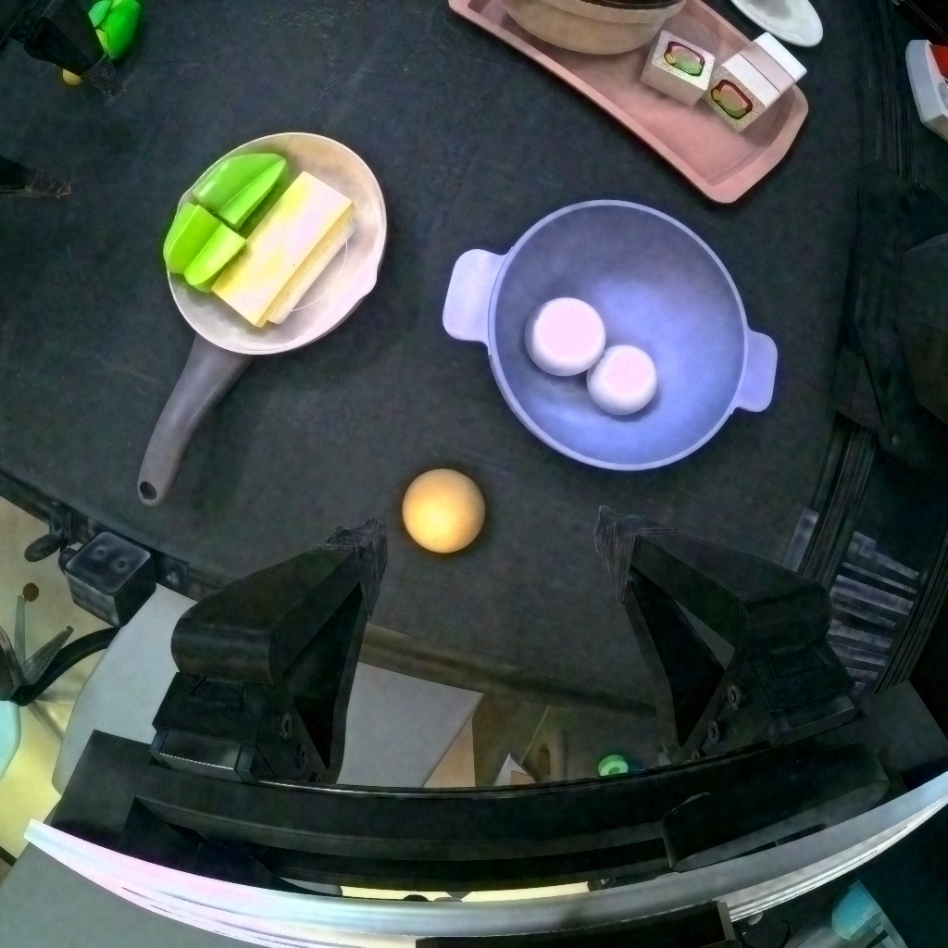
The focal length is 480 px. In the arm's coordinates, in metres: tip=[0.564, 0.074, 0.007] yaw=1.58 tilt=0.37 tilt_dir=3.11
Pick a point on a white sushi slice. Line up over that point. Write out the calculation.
White sushi slice: pixel (666, 69)
Going straight down, the gripper lands at: (477, 472)
Error right in the picture ~ 0.114 m
Error up in the picture ~ 0.235 m
Picture right, in the arm's axes = (cos(yaw), sin(yaw)) = (cos(1.58), sin(1.58)) = (-0.009, 1.000)
Picture up, in the arm's axes = (-sin(yaw), cos(yaw)) = (-1.000, -0.009)
Move = error right * picture right + error up * picture up = 0.114 * (-0.009, 1.000) + 0.235 * (-1.000, -0.009) = (-0.236, 0.112) m
Target = tip + move = (0.564, 0.074) + (-0.236, 0.112) = (0.328, 0.186) m
Length of the move = sqrt((-0.236)**2 + 0.112**2) = 0.261 m
Already lined up (within 0.02 m)? 0.261 >= 0.02, so no
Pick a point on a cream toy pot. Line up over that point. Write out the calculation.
Cream toy pot: pixel (623, 32)
Going straight down, the gripper lands at: (477, 472)
Error right in the picture ~ 0.086 m
Error up in the picture ~ 0.250 m
Picture right, in the arm's axes = (cos(yaw), sin(yaw)) = (cos(1.58), sin(1.58)) = (-0.009, 1.000)
Picture up, in the arm's axes = (-sin(yaw), cos(yaw)) = (-1.000, -0.009)
Move = error right * picture right + error up * picture up = 0.086 * (-0.009, 1.000) + 0.250 * (-1.000, -0.009) = (-0.251, 0.084) m
Target = tip + move = (0.564, 0.074) + (-0.251, 0.084) = (0.313, 0.158) m
Length of the move = sqrt((-0.251)**2 + 0.084**2) = 0.265 m
Already lined up (within 0.02 m)? 0.265 >= 0.02, so no
